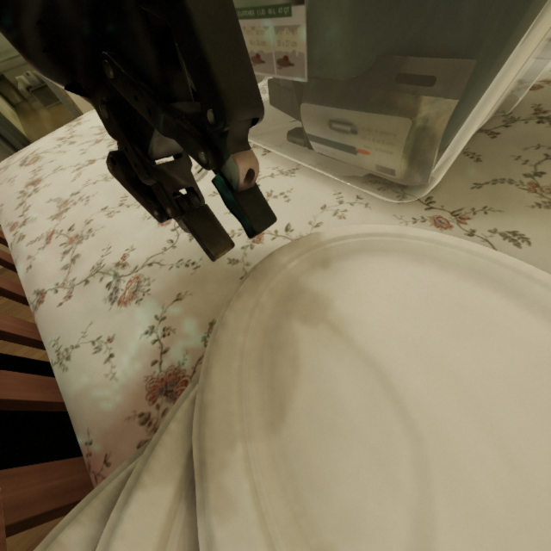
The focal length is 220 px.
whats closer to the camera the spot at pixel (417, 240) or the spot at pixel (526, 164) the spot at pixel (417, 240)
What's the distance to the spot at pixel (301, 404) from the camera position? around 3.9 inches
Tell which is farther away: the spot at pixel (414, 402) or the spot at pixel (310, 534). the spot at pixel (414, 402)
If you stretched a string from the spot at pixel (374, 519) straight to the spot at pixel (310, 534), how long would it be? around 0.9 inches
How much distance lies between the spot at pixel (463, 498) and the spot at pixel (526, 164), point to point? around 13.8 inches
